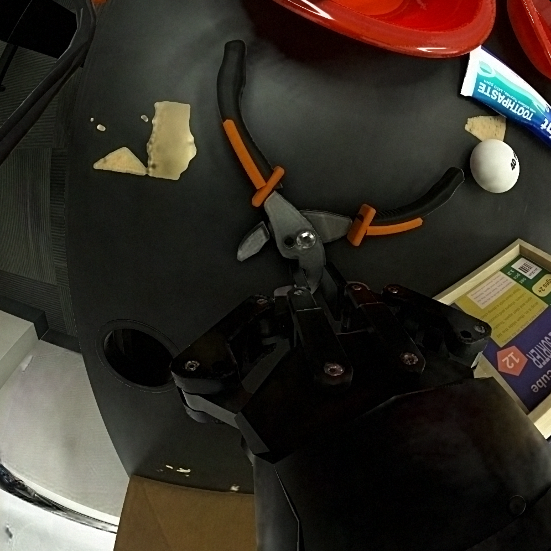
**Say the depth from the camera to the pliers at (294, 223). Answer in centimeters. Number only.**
15.0

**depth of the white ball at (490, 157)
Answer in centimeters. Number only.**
12.6

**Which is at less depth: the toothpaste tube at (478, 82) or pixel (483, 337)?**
pixel (483, 337)

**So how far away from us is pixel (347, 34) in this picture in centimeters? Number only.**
8.2

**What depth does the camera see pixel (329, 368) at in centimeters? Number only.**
7.5

